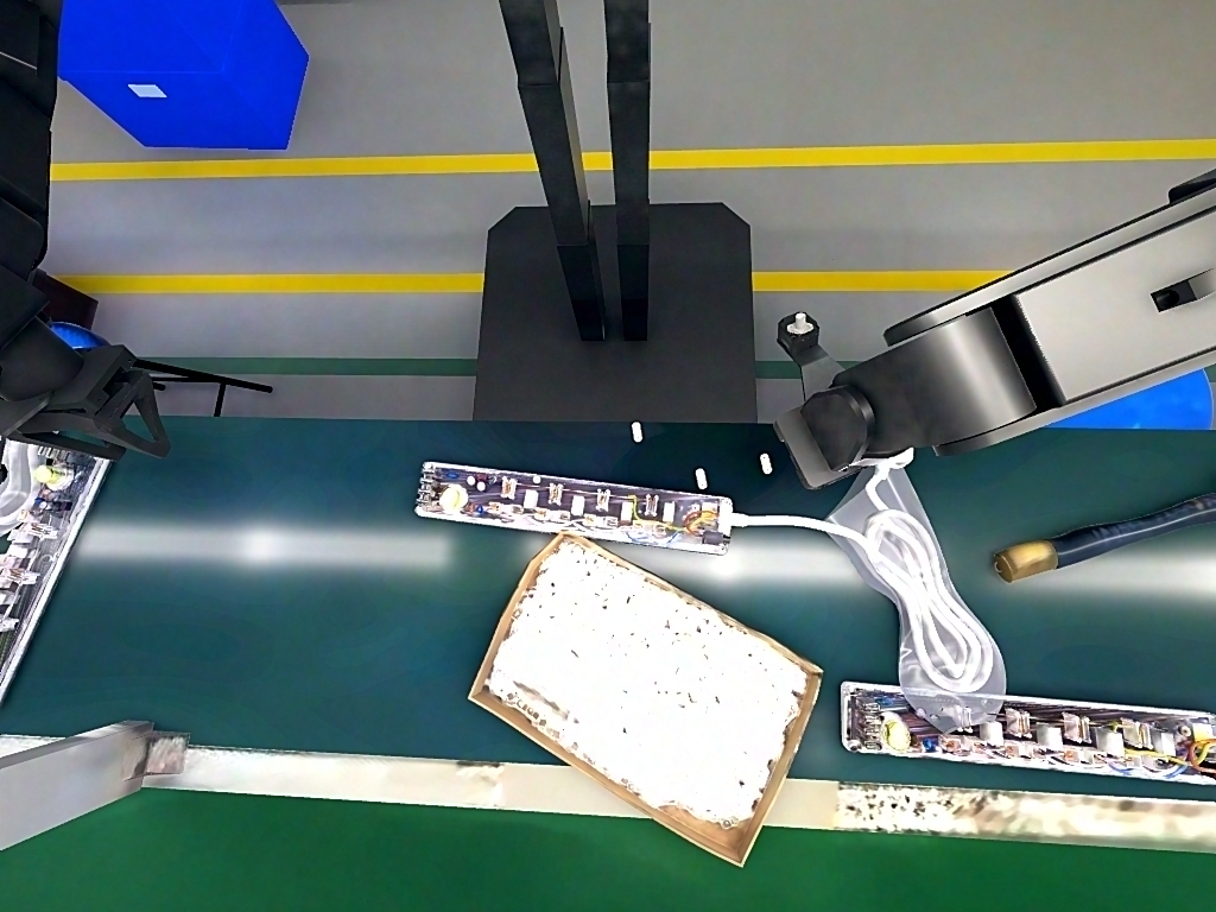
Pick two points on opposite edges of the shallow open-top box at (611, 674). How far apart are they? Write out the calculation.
True size ≈ 31.1 cm
Endpoints: (501, 616), (788, 769)
Apparent size = √((788 − 501)² + (769 − 616)²) = 325 px
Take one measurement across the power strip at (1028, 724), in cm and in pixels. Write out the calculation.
True size ≈ 6.4 cm
Endpoints: (1025, 766), (1031, 697)
Apparent size = √((1031 − 1025)² + (766 − 697)²) = 69 px
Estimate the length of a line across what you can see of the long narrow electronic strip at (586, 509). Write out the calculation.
True size ≈ 33.1 cm
Endpoints: (418, 488), (730, 527)
Apparent size = √((730 − 418)² + (527 − 488)²) = 314 px
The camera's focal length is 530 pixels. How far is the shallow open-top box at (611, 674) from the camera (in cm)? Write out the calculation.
Distance = focal length × true size / apparent size = 530 × 31.1 / 325 = 50.7 cm
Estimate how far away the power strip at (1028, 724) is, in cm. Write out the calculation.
Distance = focal length × true size / apparent size = 530 × 6.4 / 69 = 49.2 cm
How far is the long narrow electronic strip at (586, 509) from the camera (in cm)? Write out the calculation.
Distance = focal length × true size / apparent size = 530 × 33.1 / 314 = 55.9 cm
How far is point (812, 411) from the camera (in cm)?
39.0
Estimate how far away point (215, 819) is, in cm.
54.3
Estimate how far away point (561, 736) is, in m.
0.514
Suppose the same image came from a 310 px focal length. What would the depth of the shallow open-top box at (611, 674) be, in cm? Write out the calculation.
Distance = focal length × true size / apparent size = 310 × 31.1 / 325 = 29.7 cm
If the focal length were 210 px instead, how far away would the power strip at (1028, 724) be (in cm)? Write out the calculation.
Distance = focal length × true size / apparent size = 210 × 6.4 / 69 = 19.5 cm
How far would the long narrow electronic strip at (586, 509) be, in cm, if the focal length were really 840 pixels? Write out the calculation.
Distance = focal length × true size / apparent size = 840 × 33.1 / 314 = 88.5 cm
